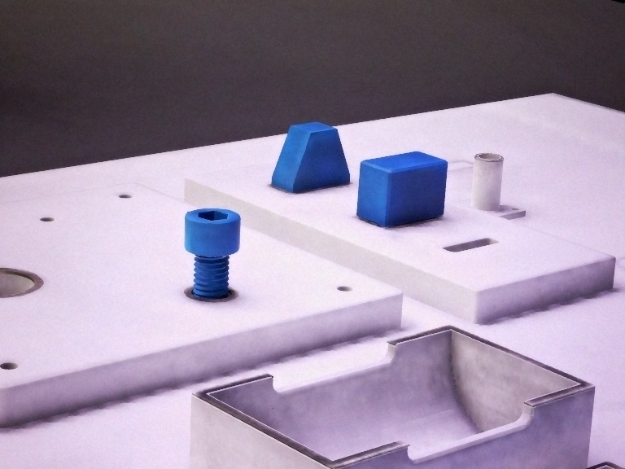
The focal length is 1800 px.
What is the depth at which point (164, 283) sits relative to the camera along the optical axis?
0.417 m

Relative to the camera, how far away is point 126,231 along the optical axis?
0.454 m

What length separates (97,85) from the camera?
686mm

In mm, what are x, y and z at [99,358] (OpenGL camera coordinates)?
(-44, -25, -369)

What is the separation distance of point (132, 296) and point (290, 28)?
0.430 metres

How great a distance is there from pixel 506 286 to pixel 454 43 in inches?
15.30

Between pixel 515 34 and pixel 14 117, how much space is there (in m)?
0.289

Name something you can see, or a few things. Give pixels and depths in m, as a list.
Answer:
- small blue fastener (208, 234): 0.401 m
- small blue block (312, 143): 0.496 m

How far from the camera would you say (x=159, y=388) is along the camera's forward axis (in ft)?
1.240

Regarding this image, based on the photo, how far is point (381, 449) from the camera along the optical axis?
304mm

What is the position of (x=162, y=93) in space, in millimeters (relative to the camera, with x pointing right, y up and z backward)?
(-57, 53, -680)

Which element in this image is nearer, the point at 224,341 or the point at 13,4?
the point at 224,341

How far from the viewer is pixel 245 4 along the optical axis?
2.875 feet

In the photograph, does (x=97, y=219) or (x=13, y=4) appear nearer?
(x=97, y=219)

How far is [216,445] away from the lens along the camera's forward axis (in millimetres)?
321

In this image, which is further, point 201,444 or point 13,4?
point 13,4

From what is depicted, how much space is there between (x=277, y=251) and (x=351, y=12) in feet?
1.442

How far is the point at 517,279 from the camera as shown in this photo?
43.3 cm
